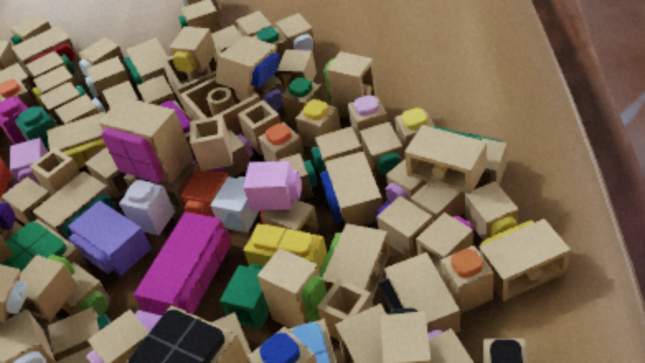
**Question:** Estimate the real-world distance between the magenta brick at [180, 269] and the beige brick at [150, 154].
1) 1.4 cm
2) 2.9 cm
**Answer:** 2

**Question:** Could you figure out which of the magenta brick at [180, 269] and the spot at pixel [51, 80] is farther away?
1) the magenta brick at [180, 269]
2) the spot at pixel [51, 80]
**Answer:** 2

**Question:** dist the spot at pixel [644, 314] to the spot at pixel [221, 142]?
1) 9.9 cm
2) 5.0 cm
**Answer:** 1

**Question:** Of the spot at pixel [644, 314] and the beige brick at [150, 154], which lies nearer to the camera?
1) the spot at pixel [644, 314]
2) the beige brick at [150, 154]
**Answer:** 1

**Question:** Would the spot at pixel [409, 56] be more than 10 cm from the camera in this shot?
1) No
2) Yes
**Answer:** 2

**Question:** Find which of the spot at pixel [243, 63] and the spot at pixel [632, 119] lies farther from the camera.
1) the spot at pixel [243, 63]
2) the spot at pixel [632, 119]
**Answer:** 2

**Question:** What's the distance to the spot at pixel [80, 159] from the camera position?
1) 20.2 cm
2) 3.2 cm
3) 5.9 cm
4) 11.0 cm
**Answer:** 1

